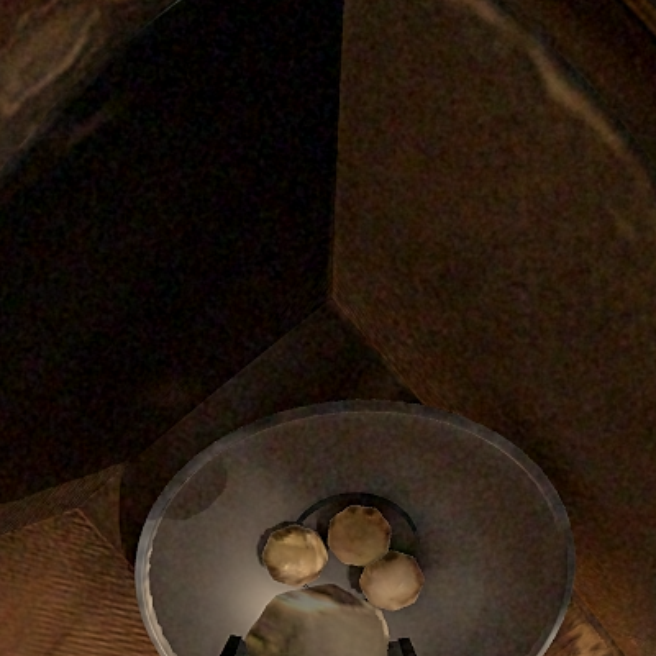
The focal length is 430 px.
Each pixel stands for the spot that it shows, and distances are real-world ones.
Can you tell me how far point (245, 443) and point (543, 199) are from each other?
19.5 cm

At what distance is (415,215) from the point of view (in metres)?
0.17

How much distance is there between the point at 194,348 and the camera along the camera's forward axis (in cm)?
23.9

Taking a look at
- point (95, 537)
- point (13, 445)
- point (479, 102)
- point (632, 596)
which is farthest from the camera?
point (95, 537)

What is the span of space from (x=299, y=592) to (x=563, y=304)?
0.13m

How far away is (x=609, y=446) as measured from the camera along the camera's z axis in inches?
6.59

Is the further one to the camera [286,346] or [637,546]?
[286,346]

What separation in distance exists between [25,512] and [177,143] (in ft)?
0.90

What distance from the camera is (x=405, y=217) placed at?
18.1 cm

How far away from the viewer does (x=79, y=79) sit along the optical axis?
8.4 cm

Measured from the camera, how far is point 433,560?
0.970ft

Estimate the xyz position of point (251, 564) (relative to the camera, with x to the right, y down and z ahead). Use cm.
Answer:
(-6.0, 18.2, 29.1)

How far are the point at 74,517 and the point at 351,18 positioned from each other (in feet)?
1.30

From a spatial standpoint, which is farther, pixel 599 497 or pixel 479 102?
pixel 599 497

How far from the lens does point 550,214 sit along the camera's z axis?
12.2cm

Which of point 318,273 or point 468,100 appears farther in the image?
point 318,273

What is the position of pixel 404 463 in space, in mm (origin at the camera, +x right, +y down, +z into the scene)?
(53, 94, 283)

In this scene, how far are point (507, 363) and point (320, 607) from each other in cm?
14.3

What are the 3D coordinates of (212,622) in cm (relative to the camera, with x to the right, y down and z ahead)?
(-8.8, 21.9, 25.8)

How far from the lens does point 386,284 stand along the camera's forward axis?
9.26 inches

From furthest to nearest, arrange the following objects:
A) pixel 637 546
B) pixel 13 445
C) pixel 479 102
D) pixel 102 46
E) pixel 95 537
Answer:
pixel 95 537, pixel 637 546, pixel 13 445, pixel 479 102, pixel 102 46

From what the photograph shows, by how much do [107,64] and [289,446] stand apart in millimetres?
234

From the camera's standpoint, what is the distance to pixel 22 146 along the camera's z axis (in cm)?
8.5
